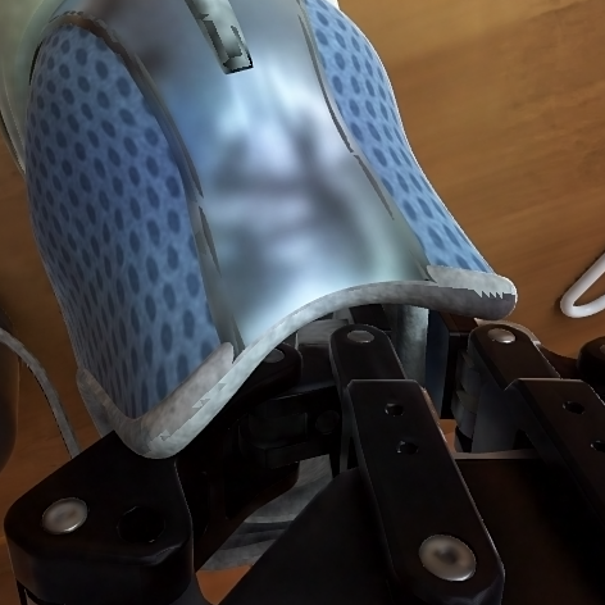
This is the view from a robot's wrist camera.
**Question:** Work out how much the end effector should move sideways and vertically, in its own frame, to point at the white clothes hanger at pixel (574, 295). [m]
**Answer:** Shift 0.160 meters right and 0.094 meters down.

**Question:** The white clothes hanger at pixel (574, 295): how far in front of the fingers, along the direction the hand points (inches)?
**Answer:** Roughly 8.2 inches.

